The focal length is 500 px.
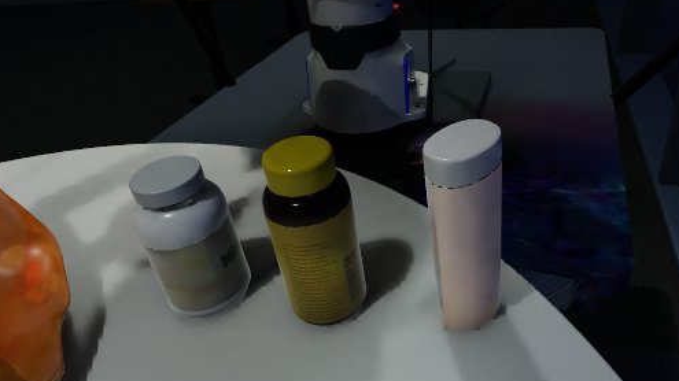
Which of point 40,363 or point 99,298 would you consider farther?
point 99,298

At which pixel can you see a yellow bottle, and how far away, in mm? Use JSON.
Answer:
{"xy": [327, 284], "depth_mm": 289}

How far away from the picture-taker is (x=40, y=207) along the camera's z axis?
0.484 meters

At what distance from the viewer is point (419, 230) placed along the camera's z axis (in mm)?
371

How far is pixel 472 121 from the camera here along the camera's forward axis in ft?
0.781

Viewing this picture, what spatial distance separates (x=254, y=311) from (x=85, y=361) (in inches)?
4.11

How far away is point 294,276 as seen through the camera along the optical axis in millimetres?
289

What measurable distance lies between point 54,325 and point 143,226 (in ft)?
0.259

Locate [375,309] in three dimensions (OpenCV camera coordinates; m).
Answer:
(0.023, 0.075, 0.316)

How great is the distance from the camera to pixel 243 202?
0.439 metres

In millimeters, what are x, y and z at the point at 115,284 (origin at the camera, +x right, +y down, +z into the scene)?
(-162, 68, 376)

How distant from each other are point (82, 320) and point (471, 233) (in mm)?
269

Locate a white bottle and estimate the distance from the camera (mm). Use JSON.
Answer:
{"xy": [194, 248], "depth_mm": 302}

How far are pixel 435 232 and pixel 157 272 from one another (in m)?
0.177

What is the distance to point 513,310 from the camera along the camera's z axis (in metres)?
0.297

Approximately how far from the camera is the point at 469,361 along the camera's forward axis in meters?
0.274

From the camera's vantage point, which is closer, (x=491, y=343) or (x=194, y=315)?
(x=491, y=343)

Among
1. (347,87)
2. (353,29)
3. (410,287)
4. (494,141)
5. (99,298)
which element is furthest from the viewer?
(347,87)

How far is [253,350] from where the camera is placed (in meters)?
0.306
